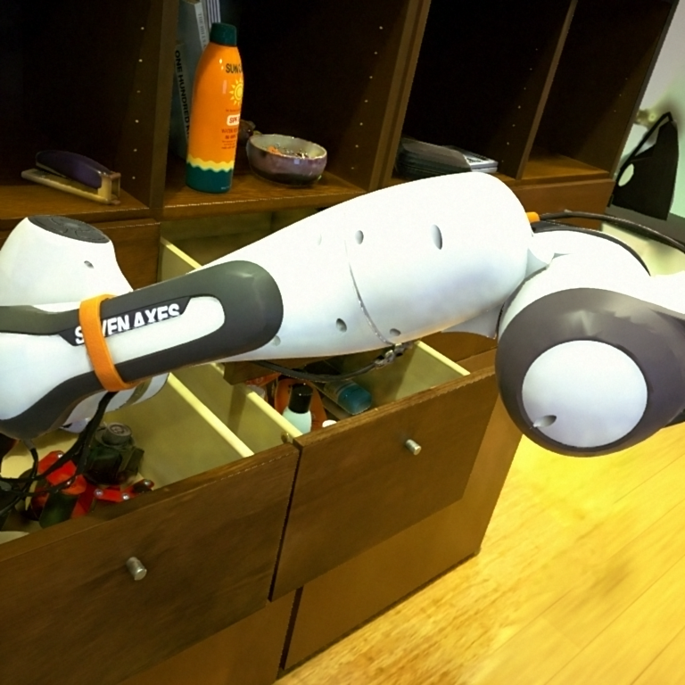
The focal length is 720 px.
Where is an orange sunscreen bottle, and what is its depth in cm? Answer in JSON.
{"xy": [218, 133], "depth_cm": 85.9}
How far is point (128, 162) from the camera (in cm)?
82.7
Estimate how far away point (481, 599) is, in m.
1.87
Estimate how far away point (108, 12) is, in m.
0.80
